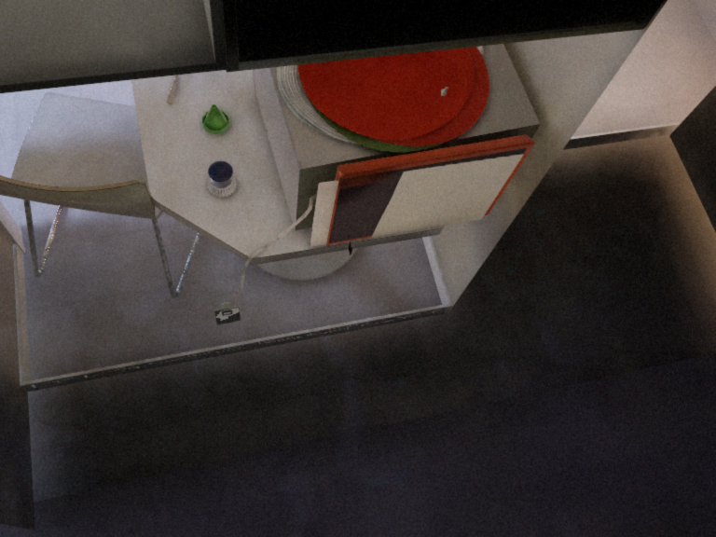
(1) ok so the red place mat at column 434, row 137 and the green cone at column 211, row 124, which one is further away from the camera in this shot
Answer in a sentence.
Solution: That's the green cone.
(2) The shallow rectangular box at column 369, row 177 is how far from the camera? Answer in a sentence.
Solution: The shallow rectangular box at column 369, row 177 sits about 1.41 m away.
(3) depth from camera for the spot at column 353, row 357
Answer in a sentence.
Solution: That's 2.33 m.
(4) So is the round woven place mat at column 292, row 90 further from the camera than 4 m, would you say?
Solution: no
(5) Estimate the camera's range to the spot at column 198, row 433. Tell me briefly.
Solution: Estimated at 2.16 m.
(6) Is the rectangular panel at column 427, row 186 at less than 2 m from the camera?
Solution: yes
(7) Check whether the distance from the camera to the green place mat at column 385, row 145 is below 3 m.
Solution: yes
